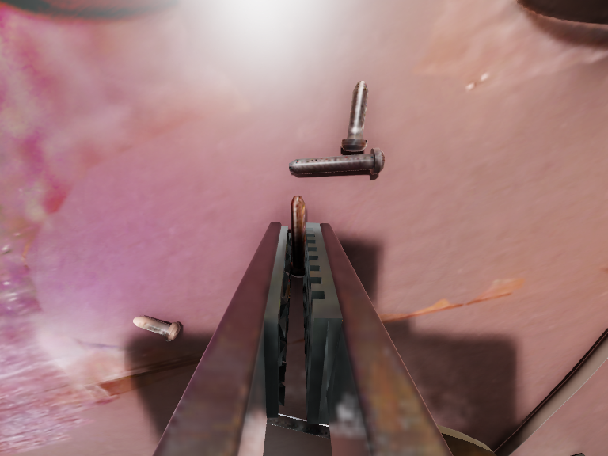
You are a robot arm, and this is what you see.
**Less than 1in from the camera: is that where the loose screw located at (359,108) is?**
Nope

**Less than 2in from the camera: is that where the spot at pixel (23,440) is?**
Nope

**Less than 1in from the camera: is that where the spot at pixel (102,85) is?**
Nope

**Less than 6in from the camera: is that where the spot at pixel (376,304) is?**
Yep

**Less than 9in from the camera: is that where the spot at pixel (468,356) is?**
Yep

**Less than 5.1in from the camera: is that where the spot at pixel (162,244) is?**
Yep

